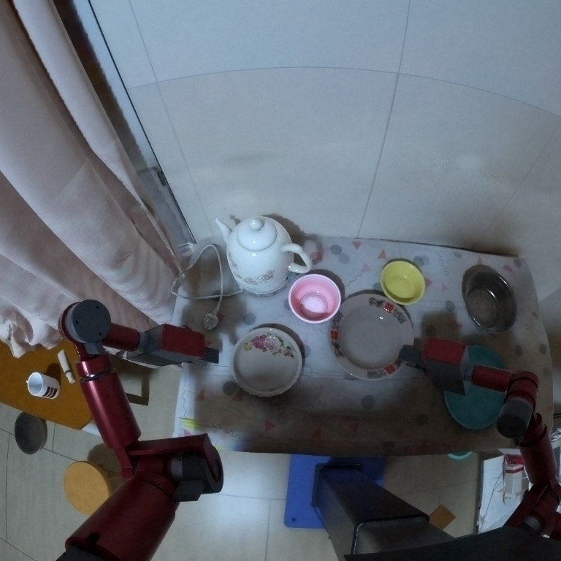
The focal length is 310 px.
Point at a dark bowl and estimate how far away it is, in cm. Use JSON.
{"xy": [488, 290], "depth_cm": 66.6}
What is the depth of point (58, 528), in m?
1.04
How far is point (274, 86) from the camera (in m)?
0.43
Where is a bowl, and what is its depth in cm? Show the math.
Location: (318, 294)
Edge pixels: (288, 298), (340, 298)
Apparent size = 340 − 288 = 52 px
Actual size ≈ 11.8 cm
Distance = focal length × actual size ÷ apparent size = 310 × 11.8 ÷ 52 = 70.3 cm
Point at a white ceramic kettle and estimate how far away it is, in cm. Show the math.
Location: (271, 264)
Edge pixels: (228, 259), (290, 238)
Apparent size = √((290 − 228)² + (259 − 238)²) = 65 px
Actual size ≈ 14.6 cm
Distance = focal length × actual size ÷ apparent size = 310 × 14.6 ÷ 65 = 69.6 cm
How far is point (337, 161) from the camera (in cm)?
57.3
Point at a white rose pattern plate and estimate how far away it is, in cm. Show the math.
Location: (261, 349)
Edge pixels: (230, 361), (301, 361)
Apparent size = 301 − 230 = 71 px
Actual size ≈ 15.5 cm
Distance = focal length × actual size ÷ apparent size = 310 × 15.5 ÷ 71 = 67.7 cm
